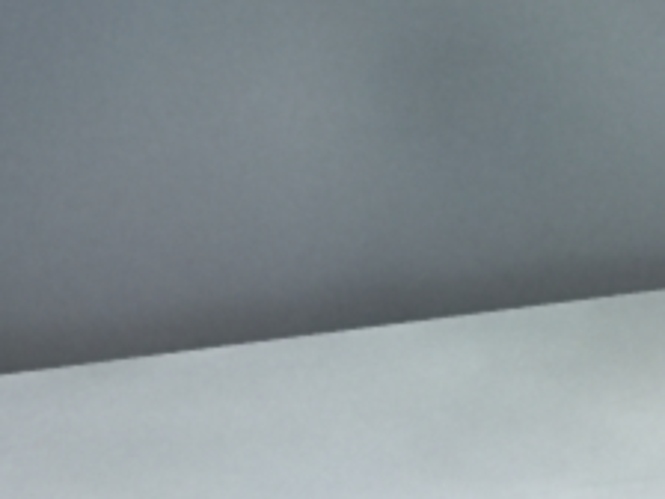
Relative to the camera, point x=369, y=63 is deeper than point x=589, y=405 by 4.8 inches.
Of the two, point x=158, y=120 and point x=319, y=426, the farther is point x=158, y=120.
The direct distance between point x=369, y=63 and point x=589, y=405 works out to 7.5 inches.
